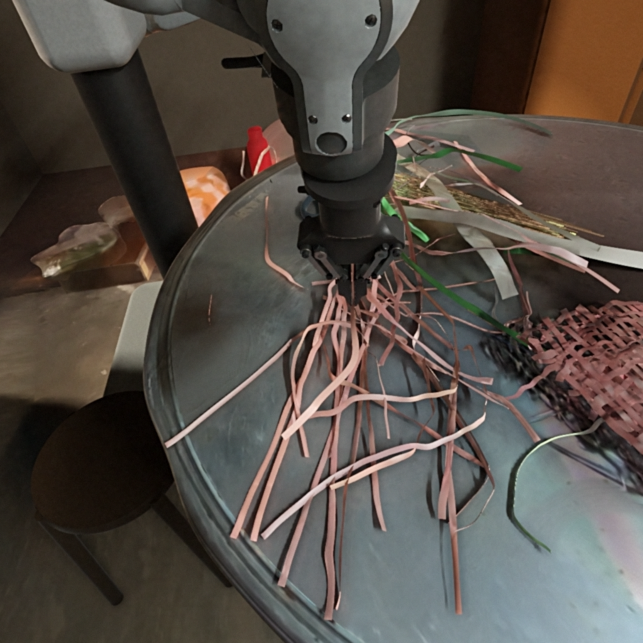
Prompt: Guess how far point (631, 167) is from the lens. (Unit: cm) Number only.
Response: 75.5

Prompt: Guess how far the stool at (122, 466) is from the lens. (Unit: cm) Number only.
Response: 83.8

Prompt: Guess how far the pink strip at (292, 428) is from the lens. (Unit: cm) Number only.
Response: 36.9

